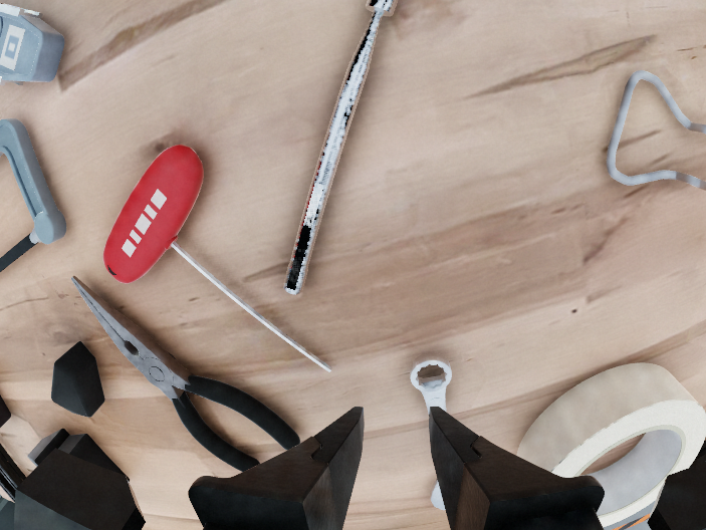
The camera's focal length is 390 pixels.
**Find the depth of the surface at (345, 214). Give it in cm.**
16.3

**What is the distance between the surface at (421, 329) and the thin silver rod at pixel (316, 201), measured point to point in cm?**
7.7

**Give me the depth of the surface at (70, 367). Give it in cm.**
18.7

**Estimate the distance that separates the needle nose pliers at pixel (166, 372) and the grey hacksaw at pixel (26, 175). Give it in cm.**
13.2

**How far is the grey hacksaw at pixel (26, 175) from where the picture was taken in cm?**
16.2

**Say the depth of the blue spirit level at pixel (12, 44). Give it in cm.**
13.0

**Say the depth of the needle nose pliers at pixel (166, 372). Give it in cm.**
19.0

